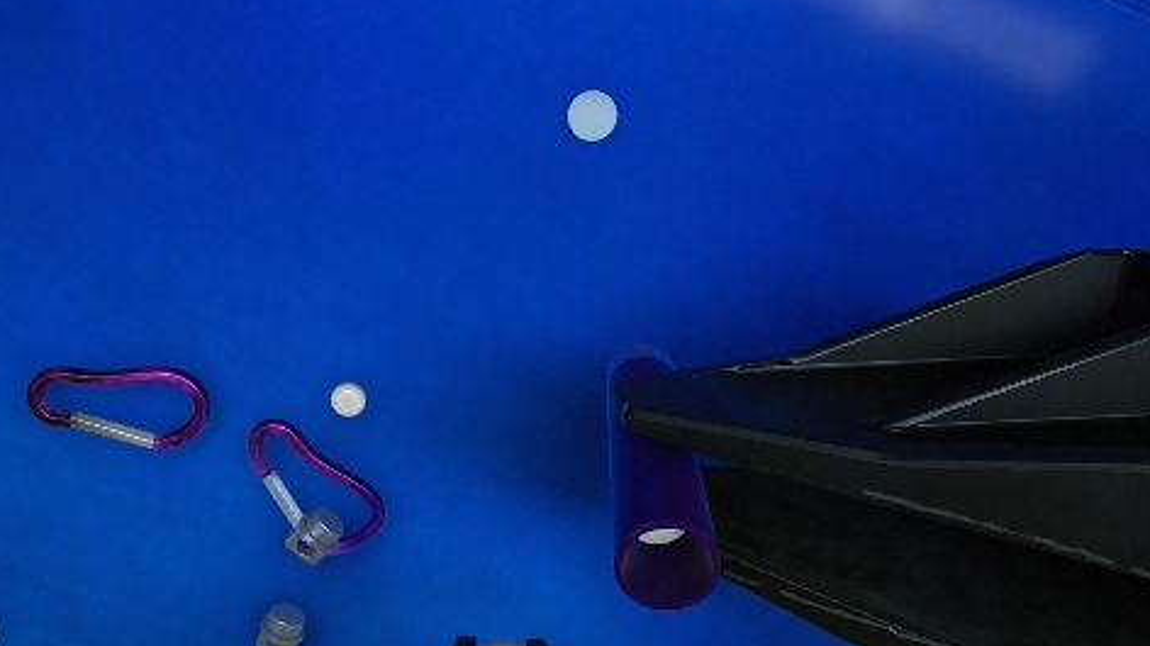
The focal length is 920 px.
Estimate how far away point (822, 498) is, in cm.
13.9
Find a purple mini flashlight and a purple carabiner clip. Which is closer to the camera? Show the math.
Purple mini flashlight: pixel (656, 578), depth ≈ 11.7 cm
Purple carabiner clip: pixel (40, 405), depth ≈ 24.0 cm
Compare the depths: 11.7 < 24.0
Closer: purple mini flashlight
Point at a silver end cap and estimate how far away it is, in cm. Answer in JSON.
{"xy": [286, 625], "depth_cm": 25.7}
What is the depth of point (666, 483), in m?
0.116
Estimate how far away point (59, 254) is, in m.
0.232
